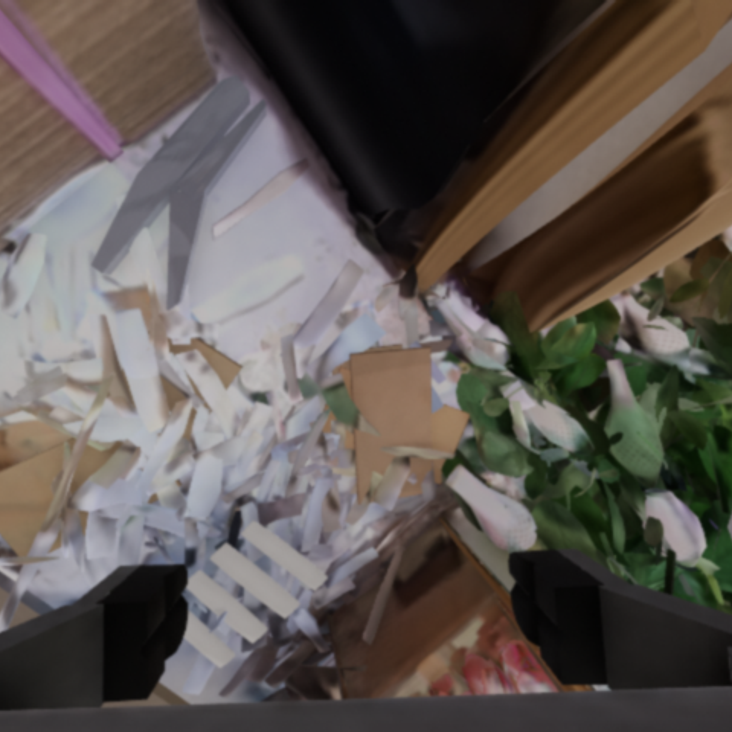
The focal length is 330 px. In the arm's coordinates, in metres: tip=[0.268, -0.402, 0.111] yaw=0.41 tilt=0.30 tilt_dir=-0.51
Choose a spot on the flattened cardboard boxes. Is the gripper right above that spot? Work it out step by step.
Flattened cardboard boxes: at (537, 130)
Where the gripper would land: (294, 398)
Offset right in the picture ~ 0.078 m
Offset up in the picture ~ 0.121 m
Picture right, in the arm's axes = (cos(yaw), sin(yaw)) = (cos(0.41), sin(0.41)) = (0.917, 0.399)
Picture up, in the arm's axes = (-sin(yaw), cos(yaw)) = (-0.399, 0.917)
Move = offset right * picture right + offset up * picture up = 0.078 * (0.917, 0.399) + 0.121 * (-0.399, 0.917) = (0.023, 0.142) m
Goal = tip + move = (0.268, -0.402) + (0.023, 0.142) = (0.291, -0.260) m
Length of the move = sqrt(0.023**2 + 0.142**2) = 0.144 m
Lined up (within 0.02 m)? 0.144 >= 0.02, so no
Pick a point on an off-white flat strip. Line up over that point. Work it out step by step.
Off-white flat strip: at (226, 561)
Where the gripper would land: (294, 398)
Offset right in the picture ~ -0.060 m
Offset up in the picture ~ -0.118 m
Picture right, in the arm's axes = (cos(yaw), sin(yaw)) = (cos(0.41), sin(0.41)) = (0.917, 0.399)
Picture up, in the arm's axes = (-sin(yaw), cos(yaw)) = (-0.399, 0.917)
Move = offset right * picture right + offset up * picture up = -0.060 * (0.917, 0.399) + (-0.118) * (-0.399, 0.917) = (-0.008, -0.132) m
Goal = tip + move = (0.268, -0.402) + (-0.008, -0.132) = (0.260, -0.534) m
Length of the move = sqrt((-0.008)**2 + (-0.132)**2) = 0.132 m
Already lined up (within 0.02 m)? 0.132 >= 0.02, so no
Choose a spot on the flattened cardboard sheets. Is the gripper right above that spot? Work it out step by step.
Flattened cardboard sheets: at (719, 176)
Where the gripper would land: (294, 398)
Offset right in the picture ~ 0.135 m
Offset up in the picture ~ 0.104 m
Picture right, in the arm's axes = (cos(yaw), sin(yaw)) = (cos(0.41), sin(0.41)) = (0.917, 0.399)
Picture up, in the arm's axes = (-sin(yaw), cos(yaw)) = (-0.399, 0.917)
Move = offset right * picture right + offset up * picture up = 0.135 * (0.917, 0.399) + 0.104 * (-0.399, 0.917) = (0.082, 0.149) m
Goal = tip + move = (0.268, -0.402) + (0.082, 0.149) = (0.350, -0.253) m
Length of the move = sqrt(0.082**2 + 0.149**2) = 0.170 m
Lined up (within 0.02 m)? 0.170 >= 0.02, so no
